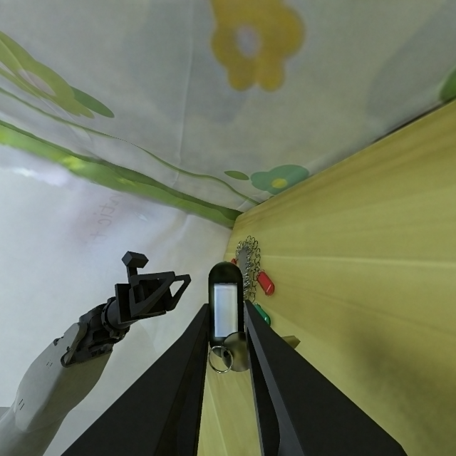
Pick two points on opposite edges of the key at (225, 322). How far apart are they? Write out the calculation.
True size ≈ 6.6 cm
Edge pixels: (221, 261), (229, 370)
Size in the image = √((229 − 221)² + (370 − 261)²) = 109 px
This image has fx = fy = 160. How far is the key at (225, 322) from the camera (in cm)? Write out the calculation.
Distance from the camera = focal length × true size / size in the image = 160 × 6.6 / 109 = 9.7 cm
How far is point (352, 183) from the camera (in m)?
0.21
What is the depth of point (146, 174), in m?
0.46
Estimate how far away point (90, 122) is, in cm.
30.8
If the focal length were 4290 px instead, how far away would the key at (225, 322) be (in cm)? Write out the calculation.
Distance from the camera = focal length × true size / size in the image = 4290 × 6.6 / 109 = 259.8 cm
